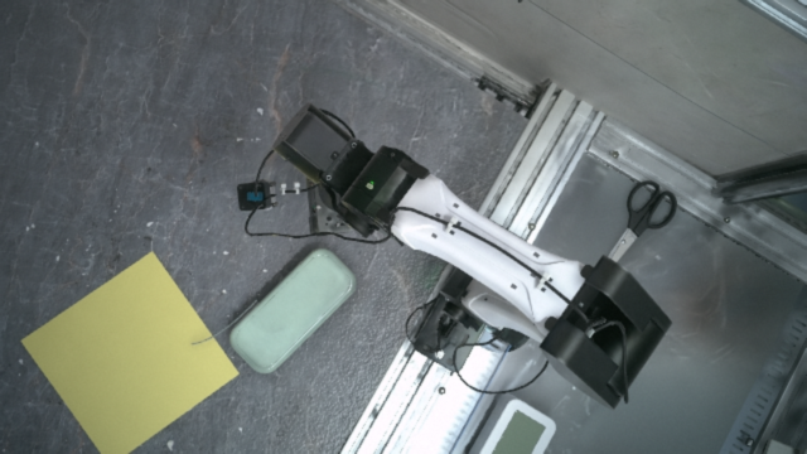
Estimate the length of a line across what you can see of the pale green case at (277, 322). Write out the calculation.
Physical size ≈ 17.7 cm
Endpoints: (238, 352), (348, 268)
Apparent size = √((348 - 238)² + (352 - 268)²) = 138 px
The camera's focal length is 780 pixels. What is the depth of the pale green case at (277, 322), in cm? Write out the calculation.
Distance = focal length · physical size / apparent size = 780 · 17.7 / 138 = 100.0 cm
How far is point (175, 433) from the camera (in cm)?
101.8
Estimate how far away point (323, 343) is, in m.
1.05
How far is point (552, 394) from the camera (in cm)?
106.9
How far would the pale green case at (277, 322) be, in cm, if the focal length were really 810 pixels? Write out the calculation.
Distance = focal length · physical size / apparent size = 810 · 17.7 / 138 = 103.9 cm
